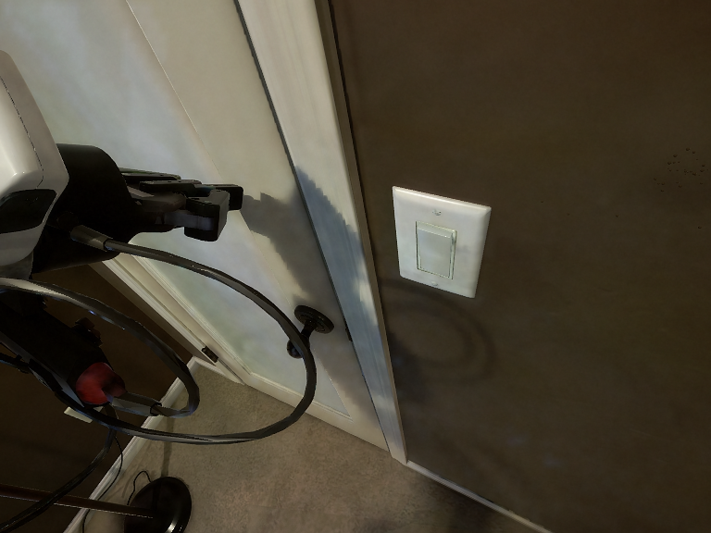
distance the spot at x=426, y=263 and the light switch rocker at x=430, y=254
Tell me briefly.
~1.5 centimetres
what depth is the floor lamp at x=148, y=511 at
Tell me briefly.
Its depth is about 122.5 centimetres.
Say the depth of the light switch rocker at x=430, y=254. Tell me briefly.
The camera is 33.5 centimetres from the light switch rocker at x=430, y=254.
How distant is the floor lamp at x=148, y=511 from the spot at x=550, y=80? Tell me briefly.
They're about 153.8 centimetres apart.
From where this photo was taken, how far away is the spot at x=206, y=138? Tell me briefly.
Its depth is about 36.4 centimetres.
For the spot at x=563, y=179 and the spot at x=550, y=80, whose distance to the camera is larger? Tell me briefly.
Probably the spot at x=563, y=179.
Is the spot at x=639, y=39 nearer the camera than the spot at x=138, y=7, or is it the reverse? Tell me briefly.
That would be the spot at x=639, y=39.
